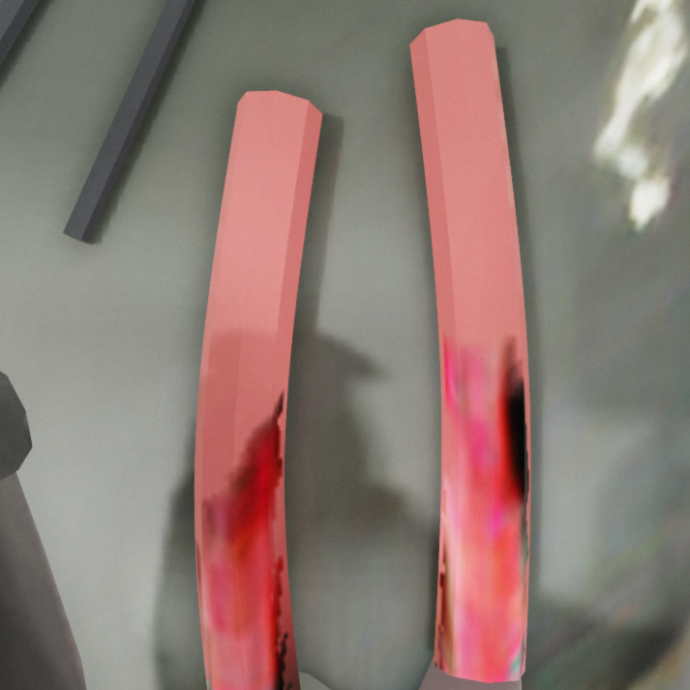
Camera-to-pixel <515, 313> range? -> 122 millimetres
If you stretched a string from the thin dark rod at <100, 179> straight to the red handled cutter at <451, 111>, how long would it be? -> 59 millimetres
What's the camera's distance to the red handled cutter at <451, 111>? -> 124 millimetres
